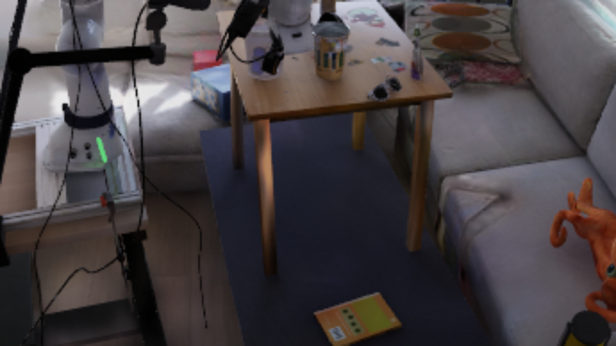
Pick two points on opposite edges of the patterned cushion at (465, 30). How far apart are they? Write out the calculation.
Real span ~ 49.0 cm
Opposite edges: (405, 28), (519, 32)
Apparent span = sqrt((519 - 405)**2 + (32 - 28)**2) = 114 px
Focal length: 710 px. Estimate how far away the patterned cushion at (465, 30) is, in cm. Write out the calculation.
Depth = focal length * real span / apparent span = 710 * 49.0 / 114 = 305.2 cm
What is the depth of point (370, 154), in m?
2.42
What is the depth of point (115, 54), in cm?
113.8
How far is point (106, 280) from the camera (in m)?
2.37
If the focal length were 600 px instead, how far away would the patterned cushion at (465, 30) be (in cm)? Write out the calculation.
Depth = focal length * real span / apparent span = 600 * 49.0 / 114 = 257.9 cm
